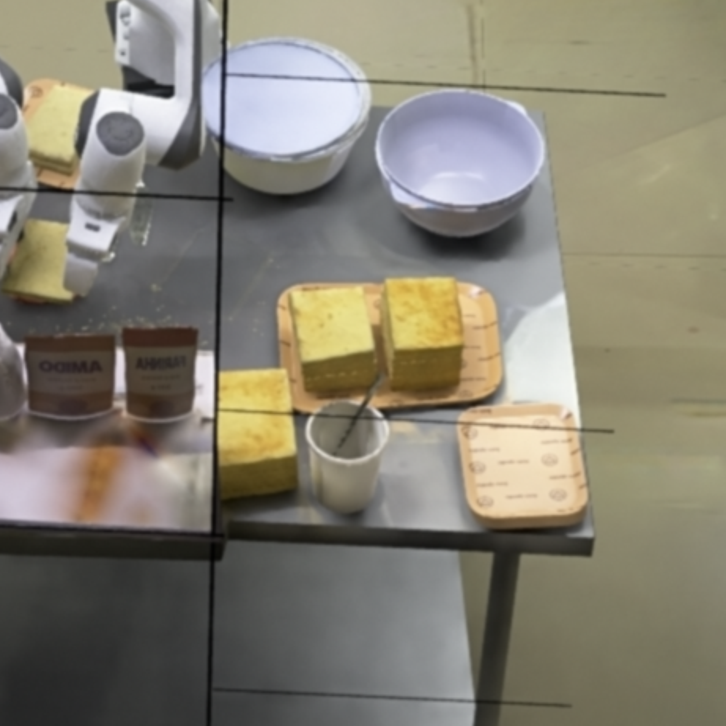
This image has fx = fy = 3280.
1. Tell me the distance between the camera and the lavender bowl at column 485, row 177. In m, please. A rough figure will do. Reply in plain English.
The z-distance from the camera to the lavender bowl at column 485, row 177 is 5.1 m.
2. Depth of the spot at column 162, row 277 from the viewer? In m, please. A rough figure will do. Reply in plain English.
The depth of the spot at column 162, row 277 is 5.0 m.
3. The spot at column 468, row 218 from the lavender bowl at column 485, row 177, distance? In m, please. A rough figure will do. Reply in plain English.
The spot at column 468, row 218 and the lavender bowl at column 485, row 177 are 0.2 m apart.
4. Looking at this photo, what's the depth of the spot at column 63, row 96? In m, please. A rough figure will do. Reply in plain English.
The distance between the lens and the spot at column 63, row 96 is 5.2 m.
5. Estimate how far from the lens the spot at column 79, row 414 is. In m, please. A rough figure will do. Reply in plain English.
The camera sees the spot at column 79, row 414 at a depth of 4.4 m.
